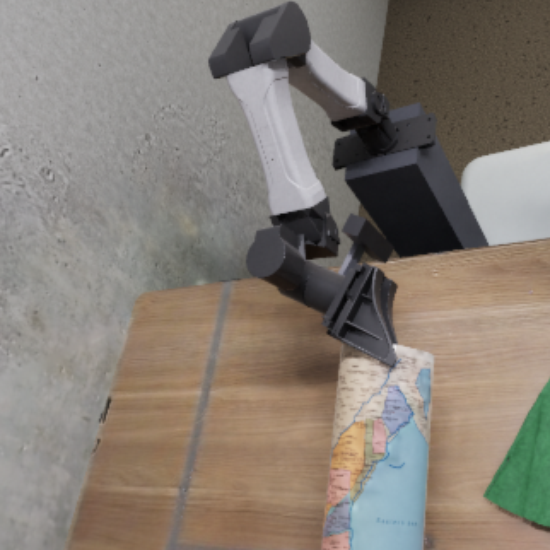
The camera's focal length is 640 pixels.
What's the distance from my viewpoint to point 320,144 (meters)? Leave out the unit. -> 2.12
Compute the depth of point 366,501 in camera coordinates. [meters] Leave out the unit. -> 0.70
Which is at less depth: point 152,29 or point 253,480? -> point 253,480
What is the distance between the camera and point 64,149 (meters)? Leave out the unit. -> 1.25
